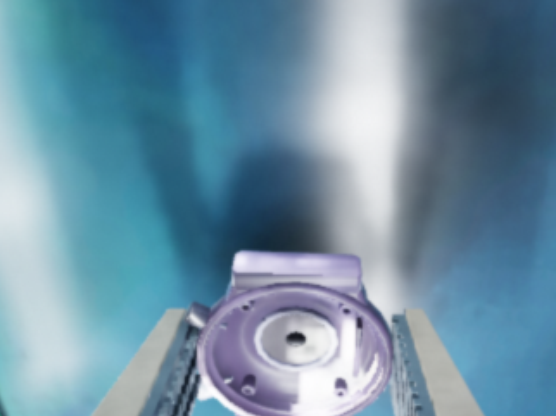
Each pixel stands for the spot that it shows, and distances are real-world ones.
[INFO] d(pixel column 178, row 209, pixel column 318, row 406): 5.8 cm
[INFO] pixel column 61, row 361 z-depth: 21.5 cm
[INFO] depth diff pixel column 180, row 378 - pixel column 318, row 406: -3.1 cm
